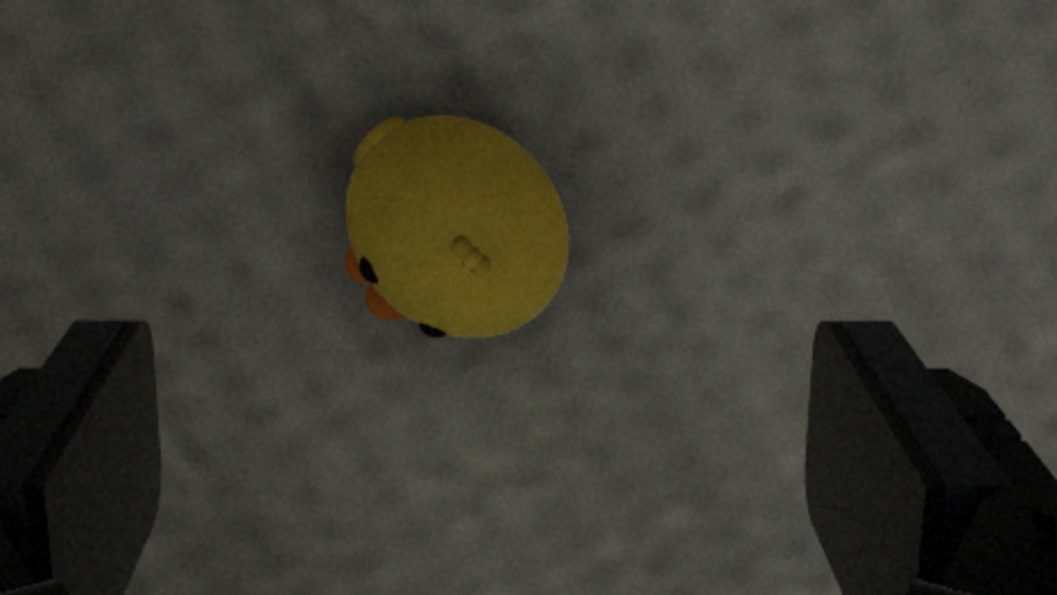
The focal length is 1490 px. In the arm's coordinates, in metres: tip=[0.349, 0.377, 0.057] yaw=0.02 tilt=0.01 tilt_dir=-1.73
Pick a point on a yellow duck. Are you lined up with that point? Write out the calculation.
Yellow duck: pixel (490, 234)
Going straight down, the gripper lands at: (482, 249)
Offset right in the image: about 0.001 m
Offset up in the image: about 0.002 m
Image right, in the arm's axes = (cos(yaw), sin(yaw)) = (cos(0.02), sin(0.02)) = (1.000, 0.020)
Image up, in the arm's axes = (-sin(yaw), cos(yaw)) = (-0.020, 1.000)
Move = offset right * image right + offset up * image up = 0.001 * (1.000, 0.020) + 0.002 * (-0.020, 1.000) = (0.001, 0.002) m
New position = tip + move = (0.349, 0.377) + (0.001, 0.002) = (0.350, 0.379) m
Distance to move = sqrt(0.001^2 + 0.002^2) = 0.002 m
Lined up (within 0.02 m)? 0.002 < 0.02, so yes
